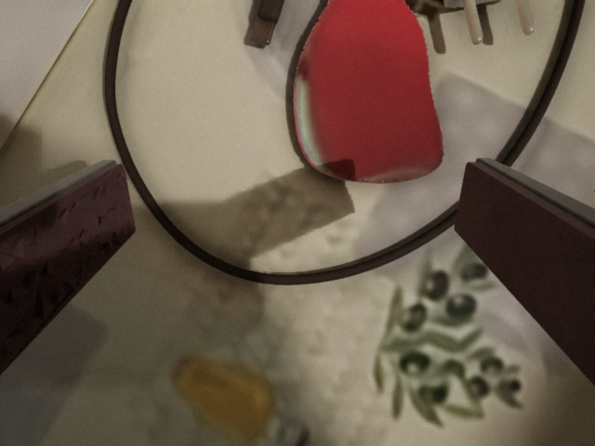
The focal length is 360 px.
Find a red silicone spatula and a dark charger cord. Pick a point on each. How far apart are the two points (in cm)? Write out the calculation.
Red silicone spatula: at (337, 82), depth ≈ 13.9 cm
Dark charger cord: at (149, 203), depth ≈ 14.0 cm
Difference across the image ≈ 8.6 cm
Depth difference = 14.0 - 13.9 = 0.1 cm
Total distance = sqrt(difference across the image^2 + depth difference^2) = sqrt(8.6^2 + 0.1^2) = 8.6 cm
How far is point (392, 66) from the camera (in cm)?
13.8
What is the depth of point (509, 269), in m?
0.07
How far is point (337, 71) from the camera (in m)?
0.14
